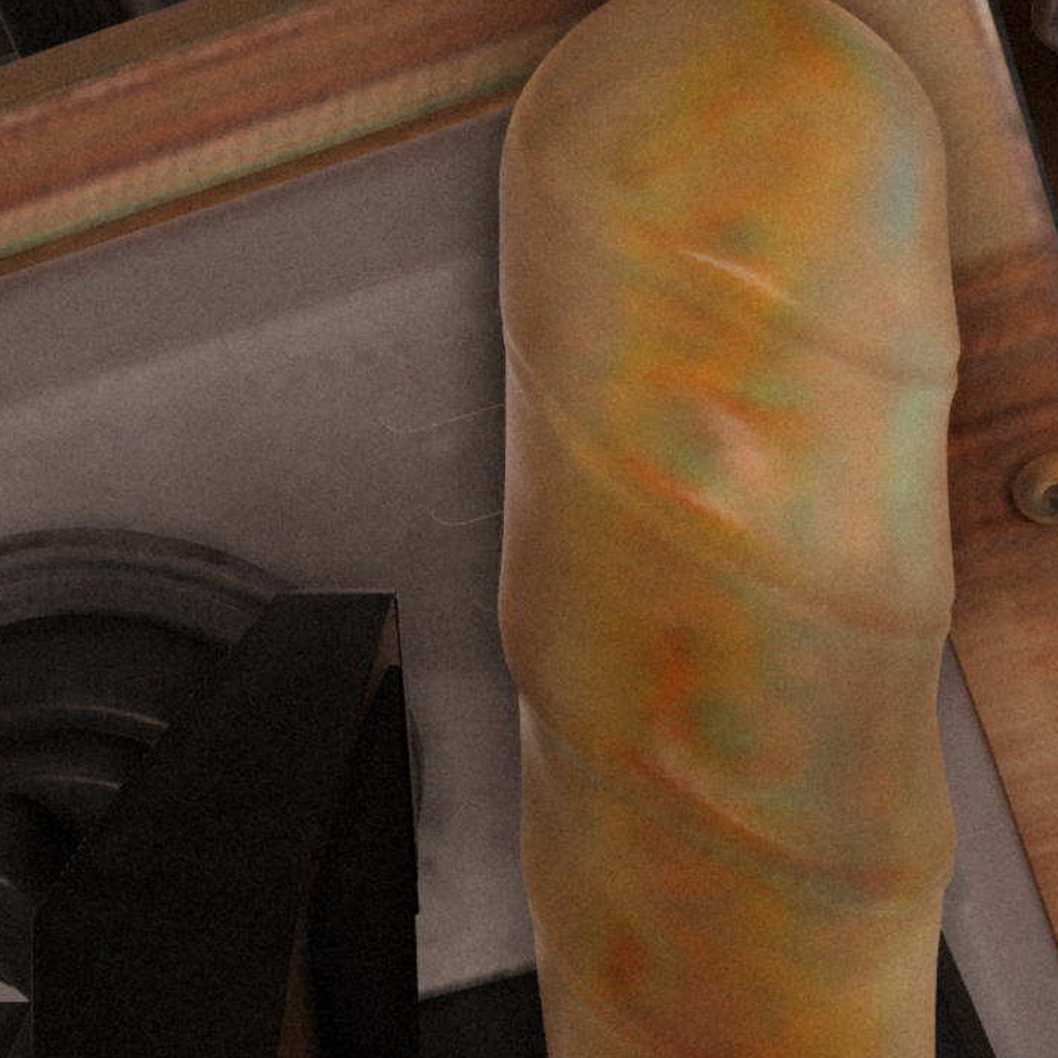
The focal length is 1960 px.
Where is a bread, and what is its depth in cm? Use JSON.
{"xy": [798, 862], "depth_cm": 13.3}
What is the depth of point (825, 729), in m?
0.131
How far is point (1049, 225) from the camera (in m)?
0.154
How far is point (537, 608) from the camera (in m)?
0.134
